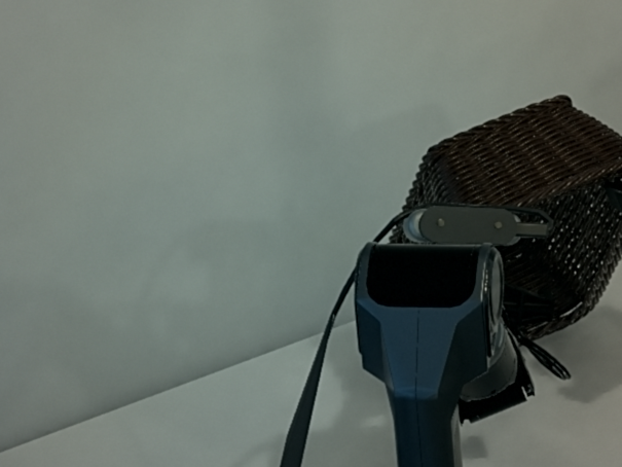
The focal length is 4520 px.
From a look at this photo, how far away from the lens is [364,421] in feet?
12.347

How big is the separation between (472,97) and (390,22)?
12.1cm

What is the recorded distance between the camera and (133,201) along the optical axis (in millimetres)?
3764

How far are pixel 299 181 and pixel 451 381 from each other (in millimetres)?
728

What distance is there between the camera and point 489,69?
3.874m

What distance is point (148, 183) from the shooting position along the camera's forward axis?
3.763 metres

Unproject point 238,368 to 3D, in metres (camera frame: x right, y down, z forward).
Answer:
(-0.062, 0.115, 3.848)

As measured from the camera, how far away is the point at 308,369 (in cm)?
383.5

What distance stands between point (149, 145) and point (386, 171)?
23.6 cm

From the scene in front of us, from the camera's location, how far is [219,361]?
3882 millimetres

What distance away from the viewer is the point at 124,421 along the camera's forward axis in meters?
3.799

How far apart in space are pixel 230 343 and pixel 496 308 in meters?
0.750

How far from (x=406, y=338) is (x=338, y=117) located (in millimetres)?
720

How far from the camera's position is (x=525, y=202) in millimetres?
3547

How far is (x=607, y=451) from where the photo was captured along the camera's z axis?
3.692m

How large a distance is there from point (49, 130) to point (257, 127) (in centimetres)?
19.4

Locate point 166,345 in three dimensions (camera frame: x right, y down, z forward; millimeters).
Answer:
(-123, 95, 3848)

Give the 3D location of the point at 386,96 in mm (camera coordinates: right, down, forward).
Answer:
(64, -116, 3836)
